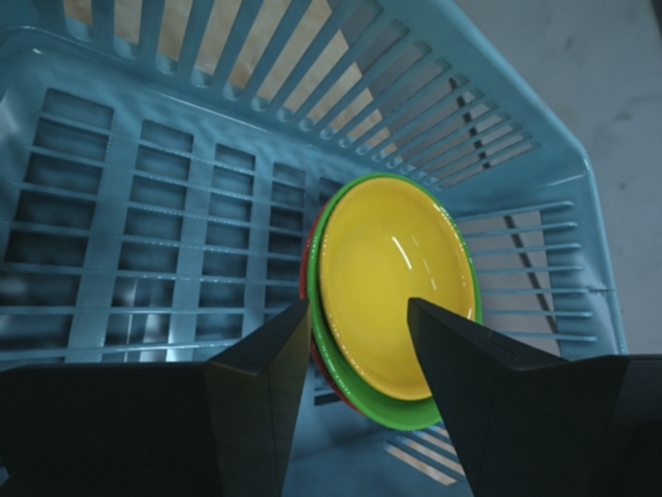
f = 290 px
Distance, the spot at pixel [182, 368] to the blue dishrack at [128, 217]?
around 18.3cm
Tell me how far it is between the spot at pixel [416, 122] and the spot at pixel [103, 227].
around 22.4cm
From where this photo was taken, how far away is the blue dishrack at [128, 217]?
around 18.0cm
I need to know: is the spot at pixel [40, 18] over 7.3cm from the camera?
yes
